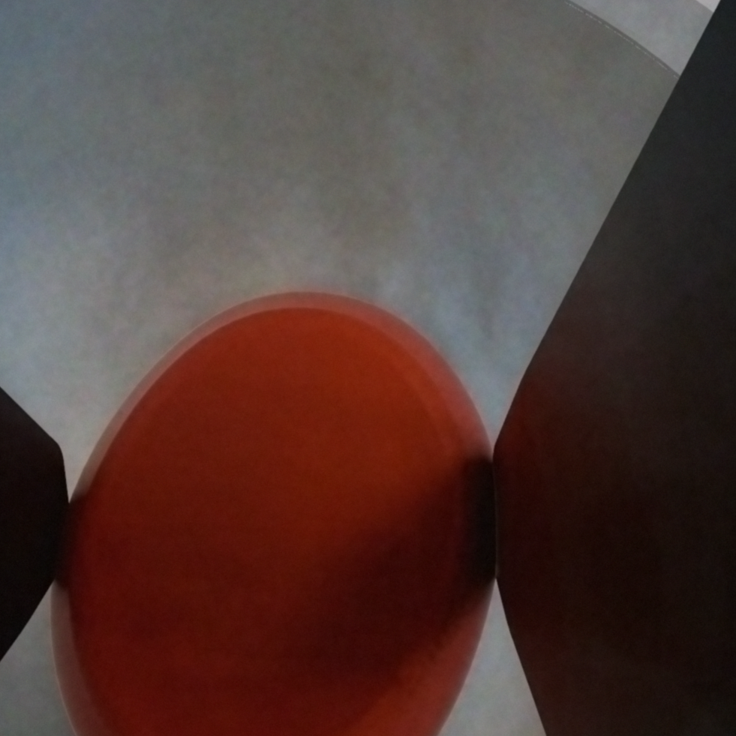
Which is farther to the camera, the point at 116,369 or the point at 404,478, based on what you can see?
the point at 116,369

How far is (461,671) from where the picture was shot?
0.083m

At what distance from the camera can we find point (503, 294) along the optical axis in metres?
0.145

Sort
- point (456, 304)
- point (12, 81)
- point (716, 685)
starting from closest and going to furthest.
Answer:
point (716, 685) < point (12, 81) < point (456, 304)

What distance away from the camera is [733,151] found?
0.035m

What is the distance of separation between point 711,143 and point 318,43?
0.107m

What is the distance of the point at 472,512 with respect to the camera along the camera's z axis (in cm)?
8.3

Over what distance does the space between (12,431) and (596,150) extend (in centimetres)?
8.8

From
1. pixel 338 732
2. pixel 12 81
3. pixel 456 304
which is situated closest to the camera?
pixel 338 732

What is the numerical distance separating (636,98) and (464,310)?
4.5 cm

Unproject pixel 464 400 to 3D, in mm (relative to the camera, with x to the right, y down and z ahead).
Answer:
(10, 3, 92)

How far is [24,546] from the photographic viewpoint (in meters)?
0.080

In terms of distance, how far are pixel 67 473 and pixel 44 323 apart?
2.5 centimetres

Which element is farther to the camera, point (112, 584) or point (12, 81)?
point (12, 81)

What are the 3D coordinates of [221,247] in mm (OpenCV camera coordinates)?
(-25, -21, 152)

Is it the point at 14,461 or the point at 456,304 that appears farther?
the point at 456,304

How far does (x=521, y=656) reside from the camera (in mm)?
75

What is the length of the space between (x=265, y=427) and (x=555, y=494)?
33mm

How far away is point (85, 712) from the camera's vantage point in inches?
3.16

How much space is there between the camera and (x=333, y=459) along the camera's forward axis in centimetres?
8.4

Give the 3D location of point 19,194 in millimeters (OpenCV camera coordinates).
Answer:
(-54, -27, 137)

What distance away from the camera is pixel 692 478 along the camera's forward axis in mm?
40
